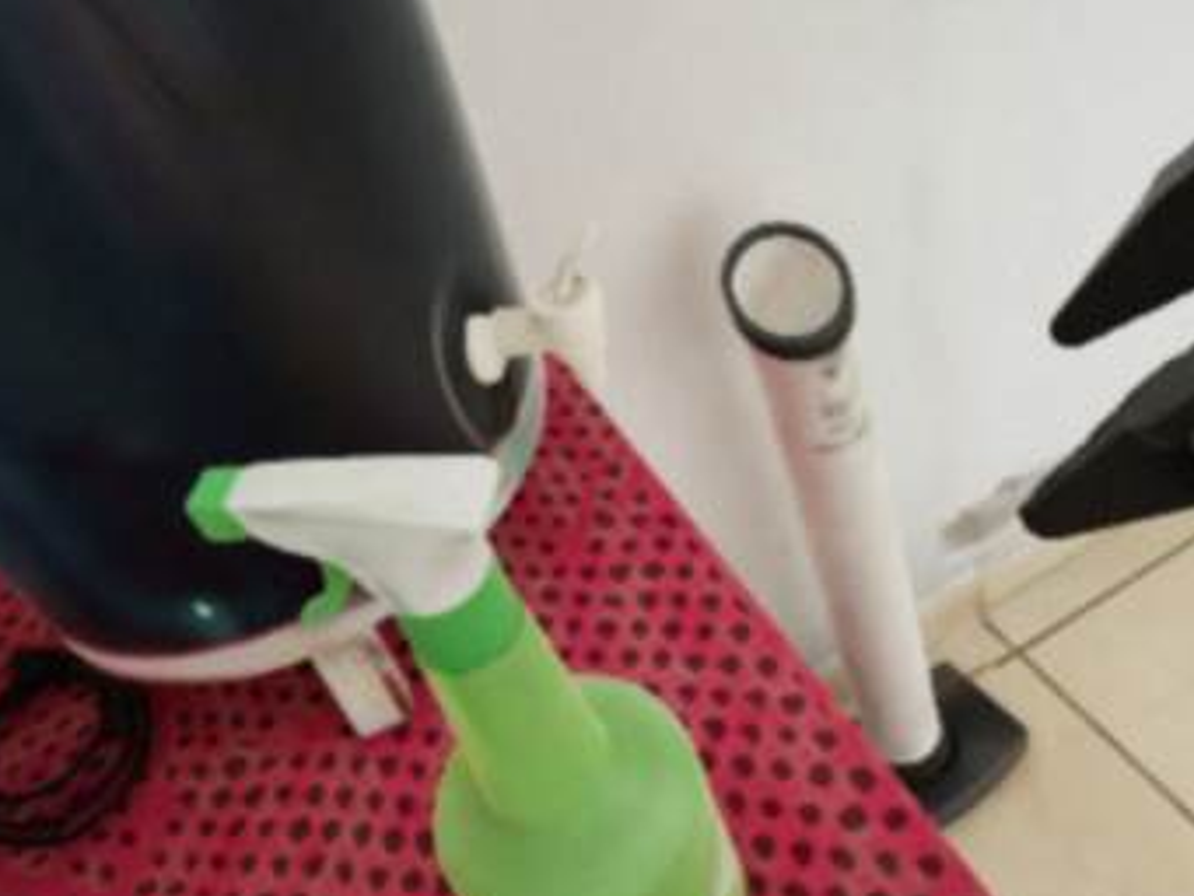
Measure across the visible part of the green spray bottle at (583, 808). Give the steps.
Actual size ≈ 7.9 cm
Endpoints: (455, 891), (689, 741)
Size in the image = sqrt((689 - 455)^2 + (891 - 741)^2) = 278 px
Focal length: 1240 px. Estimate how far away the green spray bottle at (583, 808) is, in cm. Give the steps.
Depth = focal length * actual size / size in the image = 1240 * 7.9 / 278 = 35.2 cm
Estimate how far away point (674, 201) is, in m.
0.872
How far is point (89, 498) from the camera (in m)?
0.406
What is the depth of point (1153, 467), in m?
0.185
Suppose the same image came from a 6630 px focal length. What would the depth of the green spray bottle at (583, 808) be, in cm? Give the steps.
Depth = focal length * actual size / size in the image = 6630 * 7.9 / 278 = 188.4 cm
